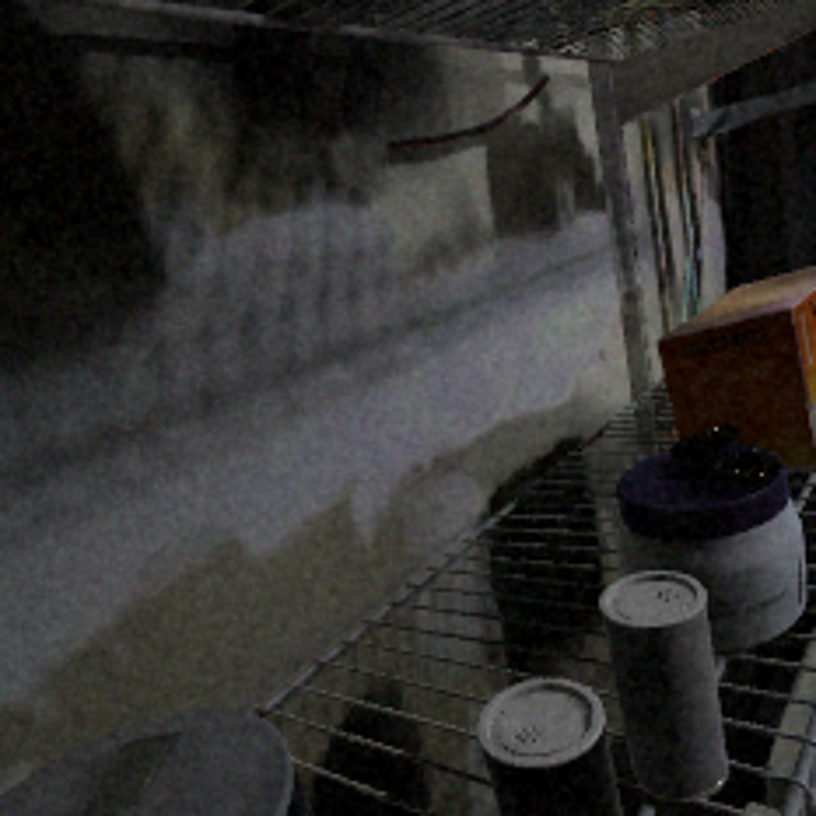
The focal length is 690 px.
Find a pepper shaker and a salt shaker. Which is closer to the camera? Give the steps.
Pepper shaker: at (565, 772), depth: about 20.7 cm
Salt shaker: at (663, 688), depth: about 26.7 cm
Depths: 20.7 < 26.7
Answer: pepper shaker
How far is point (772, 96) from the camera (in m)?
1.031
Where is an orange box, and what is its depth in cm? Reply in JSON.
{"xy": [772, 362], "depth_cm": 50.1}
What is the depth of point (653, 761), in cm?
28.5
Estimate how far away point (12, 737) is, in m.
0.345
